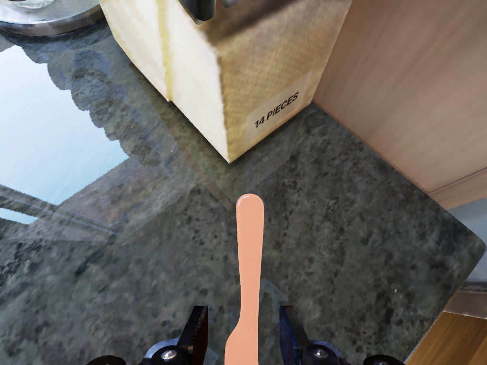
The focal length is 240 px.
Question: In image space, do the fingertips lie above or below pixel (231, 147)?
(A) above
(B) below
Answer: (B) below

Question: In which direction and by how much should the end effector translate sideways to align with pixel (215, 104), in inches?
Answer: 0.7 in to the left

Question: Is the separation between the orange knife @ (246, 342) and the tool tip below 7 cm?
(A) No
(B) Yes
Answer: (B) Yes

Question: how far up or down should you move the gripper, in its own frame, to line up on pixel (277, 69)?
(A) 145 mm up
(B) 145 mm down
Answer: (A) 145 mm up

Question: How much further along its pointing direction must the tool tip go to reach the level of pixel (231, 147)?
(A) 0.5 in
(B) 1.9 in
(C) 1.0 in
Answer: (B) 1.9 in

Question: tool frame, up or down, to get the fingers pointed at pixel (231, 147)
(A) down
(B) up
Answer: (B) up

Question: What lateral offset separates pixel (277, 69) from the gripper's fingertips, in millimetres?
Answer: 20 mm to the right

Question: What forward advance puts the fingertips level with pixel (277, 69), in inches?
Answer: 0.3 in

